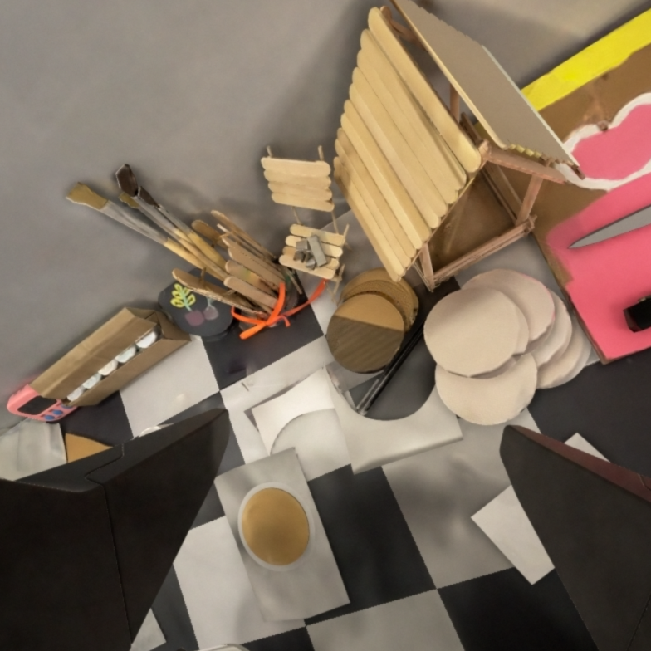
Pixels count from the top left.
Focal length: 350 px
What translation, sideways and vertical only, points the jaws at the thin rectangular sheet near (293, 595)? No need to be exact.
5 centimeters to the left, 29 centimeters down
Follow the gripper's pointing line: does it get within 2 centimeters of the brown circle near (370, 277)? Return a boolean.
False
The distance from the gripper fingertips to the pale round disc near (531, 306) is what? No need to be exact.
Around 24 centimeters
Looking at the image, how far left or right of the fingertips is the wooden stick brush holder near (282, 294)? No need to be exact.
7 centimeters to the left
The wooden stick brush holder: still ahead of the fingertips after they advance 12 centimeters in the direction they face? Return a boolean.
True
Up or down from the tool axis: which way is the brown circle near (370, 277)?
Up
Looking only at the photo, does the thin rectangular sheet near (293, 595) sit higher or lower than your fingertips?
Lower
